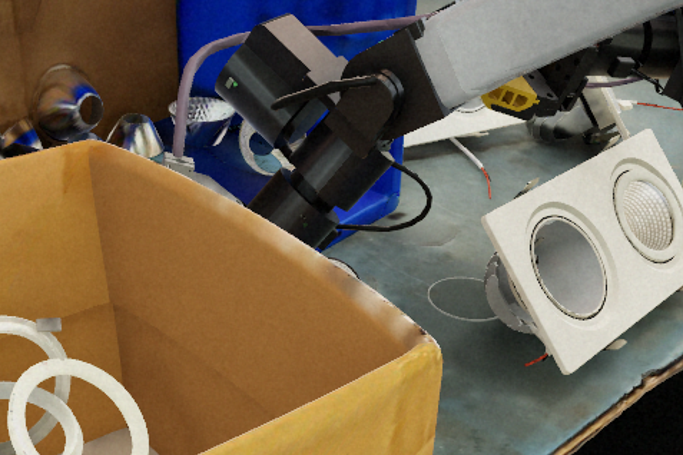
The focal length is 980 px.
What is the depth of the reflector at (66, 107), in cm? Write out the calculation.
Physical span: about 6.9 cm
Edge pixels: (42, 131), (90, 84)
Apparent span = sqrt((90 - 42)^2 + (131 - 84)^2) = 67 px
Distance = focal length * physical span / apparent span = 980 * 6.9 / 67 = 100.9 cm
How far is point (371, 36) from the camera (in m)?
0.969
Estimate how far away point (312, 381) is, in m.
0.523
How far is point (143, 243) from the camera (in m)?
0.609
